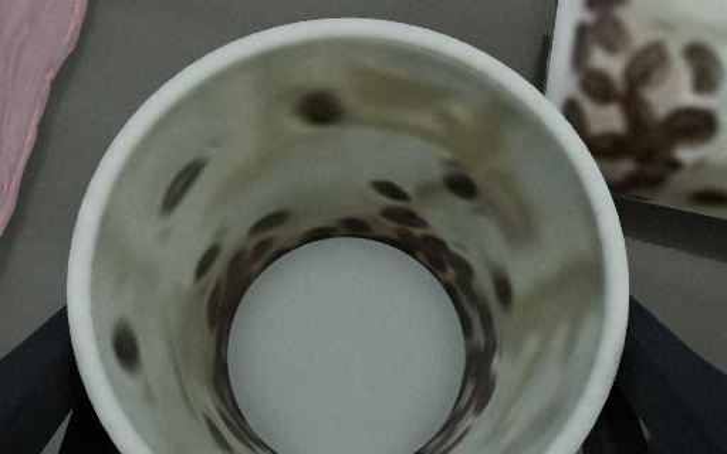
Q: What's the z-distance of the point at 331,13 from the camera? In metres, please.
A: 0.248 m
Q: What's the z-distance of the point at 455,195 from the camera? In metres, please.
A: 0.160 m
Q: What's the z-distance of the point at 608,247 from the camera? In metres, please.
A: 0.114 m
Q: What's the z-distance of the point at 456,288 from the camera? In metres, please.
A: 0.191 m
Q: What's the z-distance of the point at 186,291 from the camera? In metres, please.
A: 0.158 m
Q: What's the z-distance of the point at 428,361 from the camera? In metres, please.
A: 0.194 m
